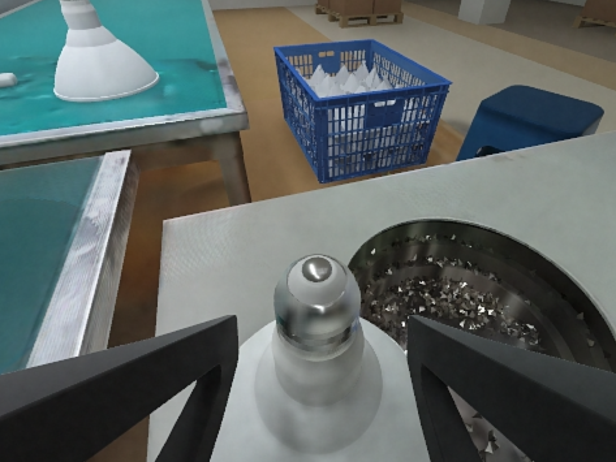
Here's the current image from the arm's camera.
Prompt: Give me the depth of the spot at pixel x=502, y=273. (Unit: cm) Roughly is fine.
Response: about 30 centimeters

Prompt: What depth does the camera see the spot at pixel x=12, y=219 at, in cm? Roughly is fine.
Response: about 21 centimeters

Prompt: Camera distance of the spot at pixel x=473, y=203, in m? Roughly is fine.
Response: about 0.29 meters

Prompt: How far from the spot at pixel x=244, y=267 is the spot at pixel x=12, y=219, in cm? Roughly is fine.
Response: about 14 centimeters

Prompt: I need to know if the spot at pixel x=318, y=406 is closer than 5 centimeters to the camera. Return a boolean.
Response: false

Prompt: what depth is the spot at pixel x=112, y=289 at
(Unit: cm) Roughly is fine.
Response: about 19 centimeters

